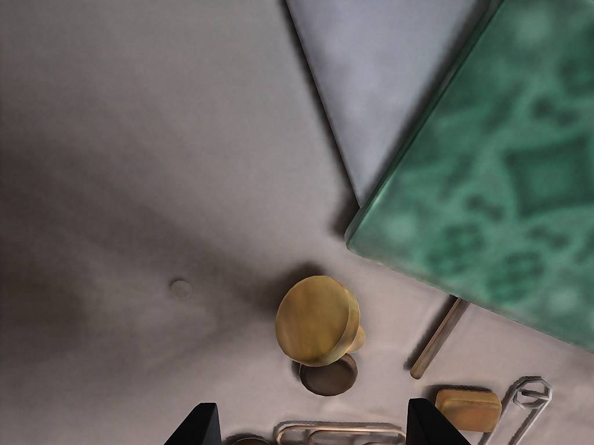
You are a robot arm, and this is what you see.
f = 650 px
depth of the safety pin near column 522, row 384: 14.4 cm.
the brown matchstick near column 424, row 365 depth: 14.0 cm.
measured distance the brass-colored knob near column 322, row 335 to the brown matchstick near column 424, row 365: 3.1 cm.
